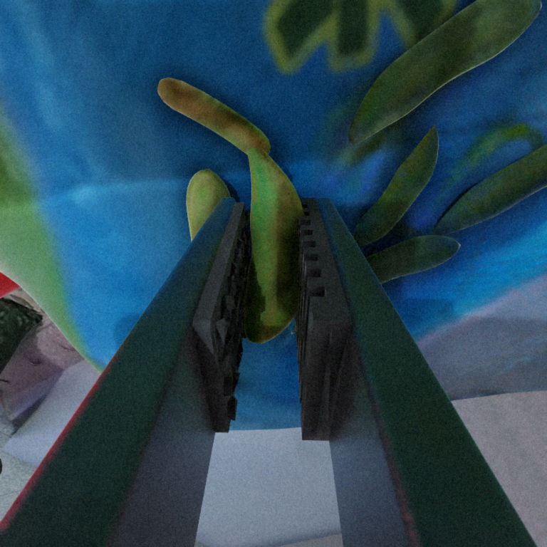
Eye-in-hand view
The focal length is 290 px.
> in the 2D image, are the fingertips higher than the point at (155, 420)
Yes.
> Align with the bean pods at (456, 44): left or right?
Right.
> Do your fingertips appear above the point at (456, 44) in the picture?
No.
